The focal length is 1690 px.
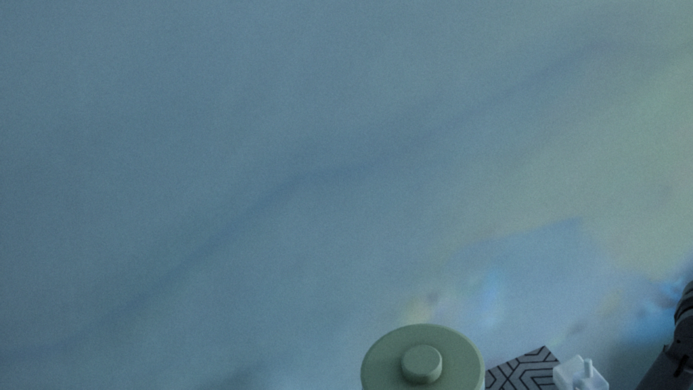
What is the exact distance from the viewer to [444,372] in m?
1.919

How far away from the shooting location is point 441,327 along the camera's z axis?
1.966 m

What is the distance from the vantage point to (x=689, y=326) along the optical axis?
1.520 meters

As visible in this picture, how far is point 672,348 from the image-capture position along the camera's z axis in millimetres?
1532

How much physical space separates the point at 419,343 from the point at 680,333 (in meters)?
0.481

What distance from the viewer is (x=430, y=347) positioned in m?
1.922

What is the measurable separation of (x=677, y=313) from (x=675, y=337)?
3.9cm

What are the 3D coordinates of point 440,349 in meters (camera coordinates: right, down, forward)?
(0.108, 0.177, 1.943)

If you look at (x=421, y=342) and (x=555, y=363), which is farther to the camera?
(x=555, y=363)

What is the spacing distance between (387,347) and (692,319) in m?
0.512

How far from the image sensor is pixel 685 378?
1.529 meters

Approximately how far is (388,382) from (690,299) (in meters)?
0.465

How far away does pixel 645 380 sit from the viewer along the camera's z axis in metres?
1.549

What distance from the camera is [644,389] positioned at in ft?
5.076

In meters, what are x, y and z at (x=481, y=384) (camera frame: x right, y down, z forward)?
(0.152, 0.213, 1.904)

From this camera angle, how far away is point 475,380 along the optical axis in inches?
75.04

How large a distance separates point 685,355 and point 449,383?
422mm

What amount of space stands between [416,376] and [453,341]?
7.6cm

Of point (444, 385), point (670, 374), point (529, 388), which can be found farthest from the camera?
point (529, 388)

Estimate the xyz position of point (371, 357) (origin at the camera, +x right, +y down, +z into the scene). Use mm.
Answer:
(29, 187, 1943)

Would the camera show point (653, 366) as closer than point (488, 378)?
Yes

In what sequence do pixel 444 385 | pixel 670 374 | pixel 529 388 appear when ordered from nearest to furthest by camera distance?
pixel 670 374, pixel 444 385, pixel 529 388
